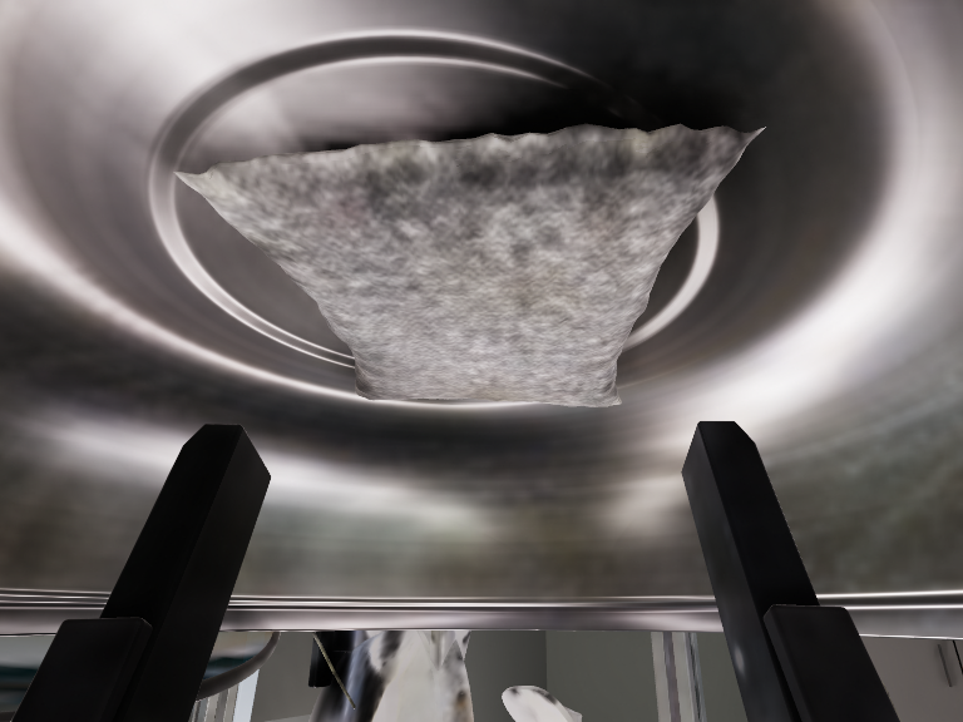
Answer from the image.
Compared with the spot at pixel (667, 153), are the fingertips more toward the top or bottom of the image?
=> bottom
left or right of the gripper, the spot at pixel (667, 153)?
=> right
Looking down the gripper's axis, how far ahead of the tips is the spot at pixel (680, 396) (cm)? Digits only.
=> 6.5
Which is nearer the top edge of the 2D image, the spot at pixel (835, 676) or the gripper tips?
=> the gripper tips
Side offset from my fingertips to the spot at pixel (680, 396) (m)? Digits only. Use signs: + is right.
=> +0.067
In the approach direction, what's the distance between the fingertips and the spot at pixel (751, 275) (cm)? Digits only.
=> 4.5
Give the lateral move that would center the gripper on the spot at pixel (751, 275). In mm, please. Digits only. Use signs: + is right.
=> +66
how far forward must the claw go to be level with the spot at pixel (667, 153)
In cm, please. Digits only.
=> 1.9
